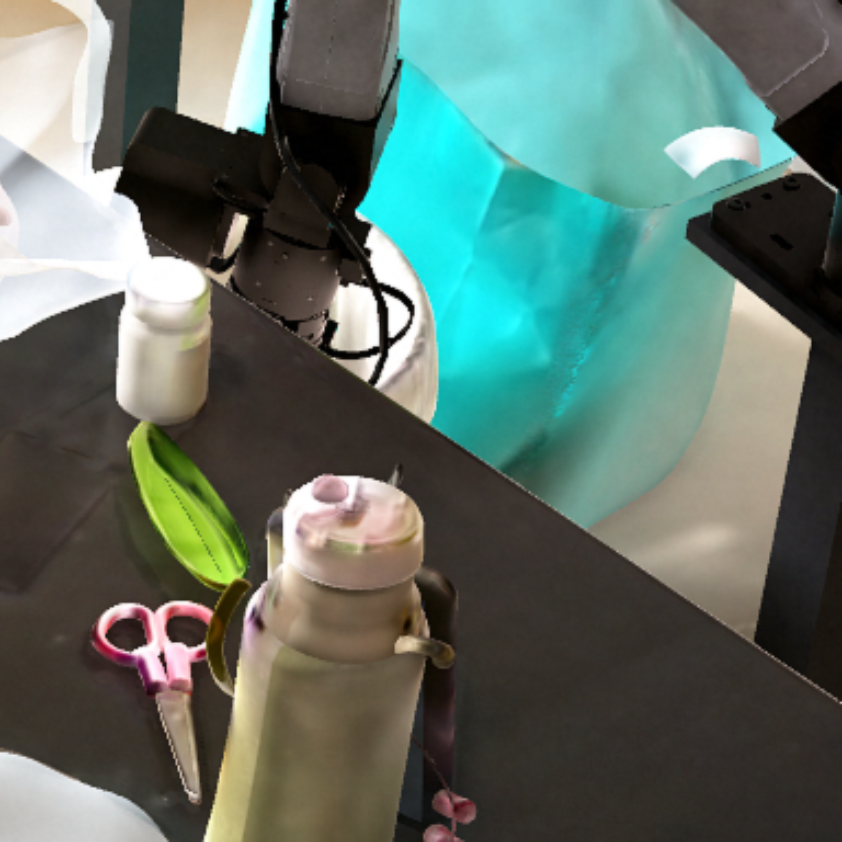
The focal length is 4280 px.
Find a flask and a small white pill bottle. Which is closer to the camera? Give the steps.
Flask: at (336, 740), depth: about 160.3 cm
Small white pill bottle: at (145, 365), depth: about 192.3 cm
Depths: 160.3 < 192.3
Closer to the camera: flask
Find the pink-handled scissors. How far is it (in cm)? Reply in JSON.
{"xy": [150, 665], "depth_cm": 180.7}
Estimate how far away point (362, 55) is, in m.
2.151
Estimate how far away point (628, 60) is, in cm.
265.1
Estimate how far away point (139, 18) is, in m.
2.696
